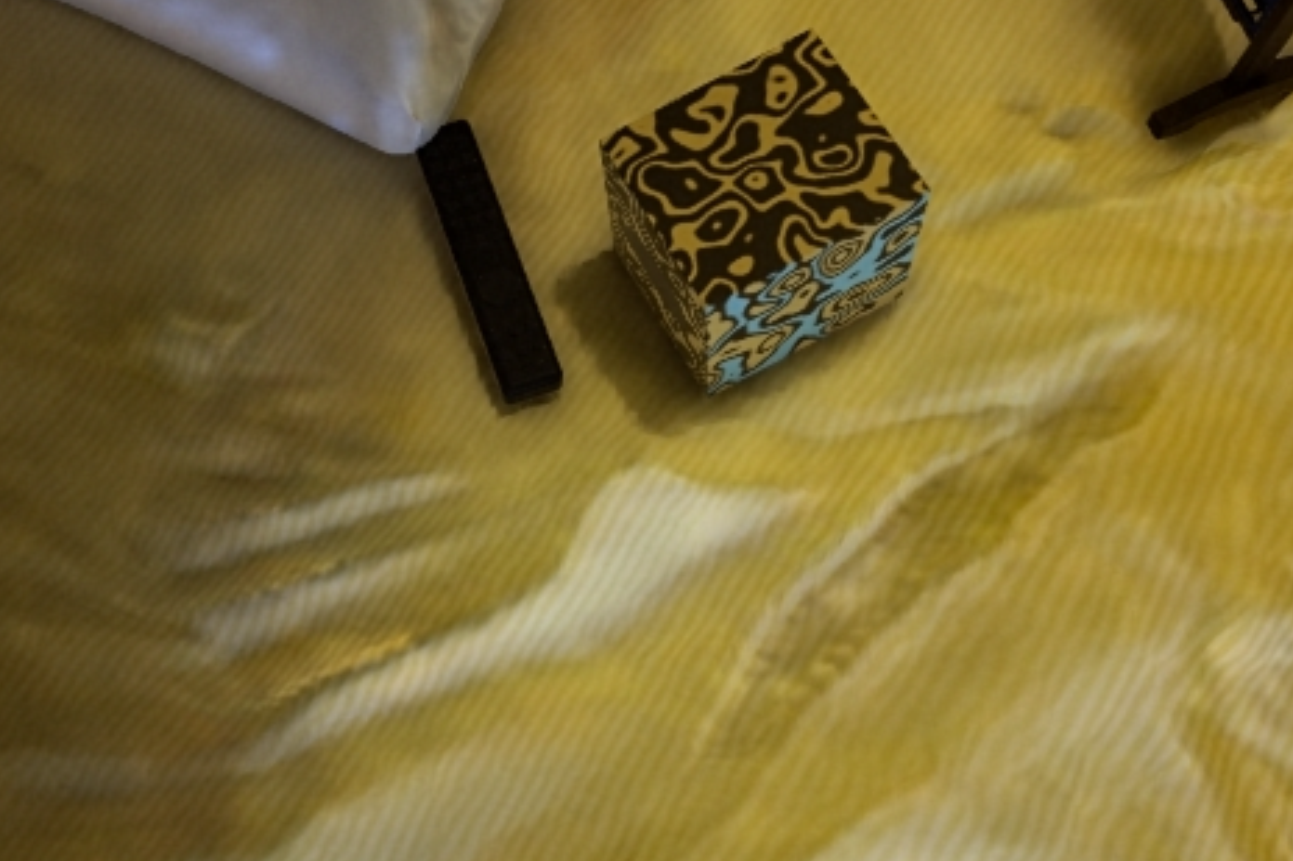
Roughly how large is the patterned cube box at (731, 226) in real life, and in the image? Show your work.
Actual size ≈ 15.7 cm
Opposite edges: (635, 278), (893, 142)
Apparent size = √((893 − 635)² + (278 − 142)²) = 292 px
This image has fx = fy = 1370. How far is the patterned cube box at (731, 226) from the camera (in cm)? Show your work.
Distance = focal length × actual size / apparent size = 1370 × 15.7 / 292 = 73.7 cm
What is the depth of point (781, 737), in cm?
69.4
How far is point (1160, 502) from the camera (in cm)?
70.6
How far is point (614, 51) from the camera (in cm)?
84.7
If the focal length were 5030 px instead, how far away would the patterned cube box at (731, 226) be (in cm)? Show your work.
Distance = focal length × actual size / apparent size = 5030 × 15.7 / 292 = 270.4 cm
